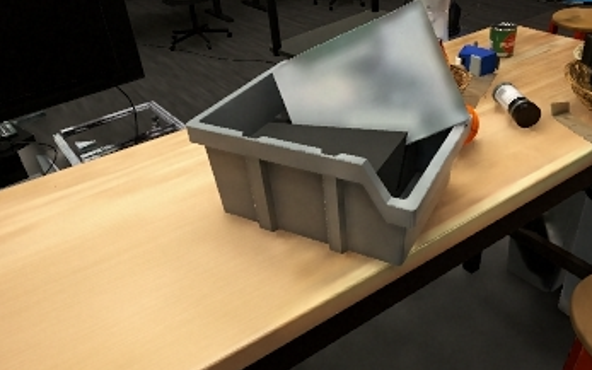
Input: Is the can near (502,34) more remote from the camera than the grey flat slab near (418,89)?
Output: yes
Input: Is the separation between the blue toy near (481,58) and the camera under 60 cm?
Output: no
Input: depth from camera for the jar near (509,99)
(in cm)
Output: Roughly 98.0 cm from the viewpoint.
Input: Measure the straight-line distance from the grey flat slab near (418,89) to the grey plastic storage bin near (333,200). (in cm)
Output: Around 24.3 cm, point to point.
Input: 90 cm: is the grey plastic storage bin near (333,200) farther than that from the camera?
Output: no
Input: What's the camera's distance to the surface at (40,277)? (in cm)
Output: Estimated at 72.3 cm.
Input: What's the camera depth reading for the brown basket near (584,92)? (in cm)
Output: The depth is 94.0 cm.
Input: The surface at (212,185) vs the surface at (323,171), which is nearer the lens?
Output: the surface at (323,171)
